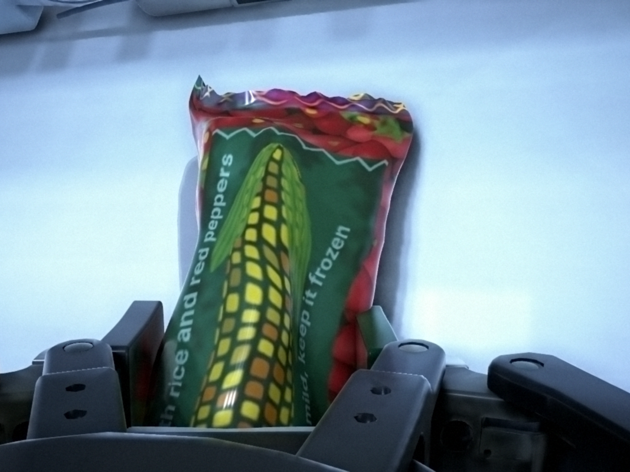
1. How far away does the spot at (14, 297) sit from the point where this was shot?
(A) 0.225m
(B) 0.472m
A
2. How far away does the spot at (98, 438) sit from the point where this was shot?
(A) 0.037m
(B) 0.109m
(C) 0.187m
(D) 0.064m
A
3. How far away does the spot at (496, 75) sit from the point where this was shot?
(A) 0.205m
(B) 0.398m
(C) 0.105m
A
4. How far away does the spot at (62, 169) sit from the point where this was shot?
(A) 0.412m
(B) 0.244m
B
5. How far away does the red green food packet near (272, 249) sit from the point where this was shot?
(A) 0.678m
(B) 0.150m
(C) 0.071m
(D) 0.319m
B
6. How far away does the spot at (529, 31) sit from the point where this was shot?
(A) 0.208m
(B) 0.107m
A
